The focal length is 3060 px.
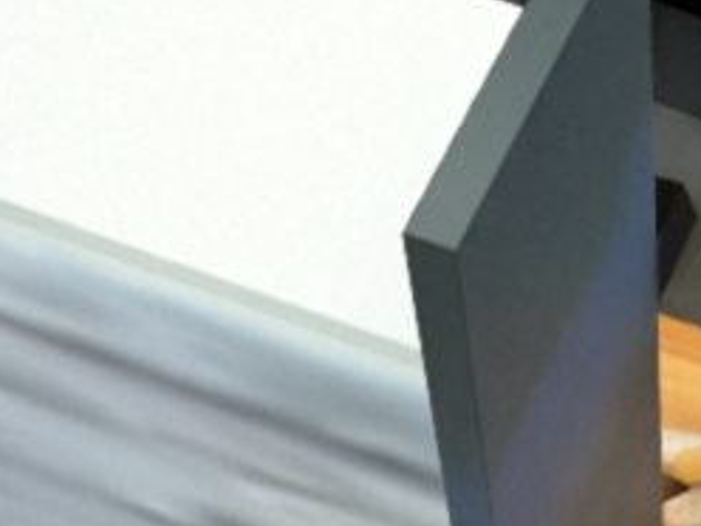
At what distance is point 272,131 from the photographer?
2.181 feet

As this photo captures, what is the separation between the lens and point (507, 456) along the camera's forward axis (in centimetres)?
63.6

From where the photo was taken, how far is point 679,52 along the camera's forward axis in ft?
6.395

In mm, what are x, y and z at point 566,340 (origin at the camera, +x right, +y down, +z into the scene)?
(46, 17, 652)

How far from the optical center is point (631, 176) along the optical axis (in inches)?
25.94

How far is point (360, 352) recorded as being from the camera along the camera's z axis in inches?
29.08

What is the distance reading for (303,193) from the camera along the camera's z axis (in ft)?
2.150

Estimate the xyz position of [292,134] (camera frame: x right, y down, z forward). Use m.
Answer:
(-0.013, -0.028, 0.664)

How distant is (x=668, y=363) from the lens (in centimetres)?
116.9

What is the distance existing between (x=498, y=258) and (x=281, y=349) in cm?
18.7

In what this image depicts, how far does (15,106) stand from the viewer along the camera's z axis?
0.673 metres

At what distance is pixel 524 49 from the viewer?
0.570 meters

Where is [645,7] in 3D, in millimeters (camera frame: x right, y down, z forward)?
(60, -52, 620)
